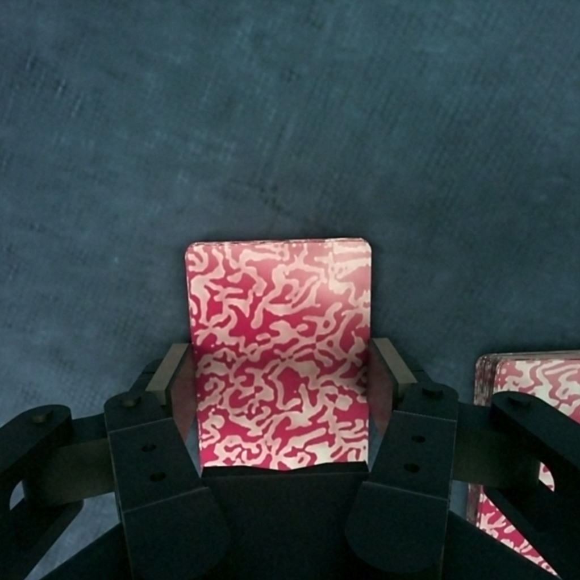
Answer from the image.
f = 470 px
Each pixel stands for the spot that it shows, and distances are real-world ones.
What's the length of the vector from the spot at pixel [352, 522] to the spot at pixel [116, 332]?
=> Around 0.118 m.
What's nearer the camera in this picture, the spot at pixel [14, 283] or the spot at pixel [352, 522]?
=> The spot at pixel [352, 522].
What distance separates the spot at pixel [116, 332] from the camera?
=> Around 0.156 m.
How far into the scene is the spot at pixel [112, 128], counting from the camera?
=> Around 0.141 m.
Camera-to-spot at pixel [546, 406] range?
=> Around 0.104 m.
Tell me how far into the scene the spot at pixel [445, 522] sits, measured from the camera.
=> Around 0.060 m.
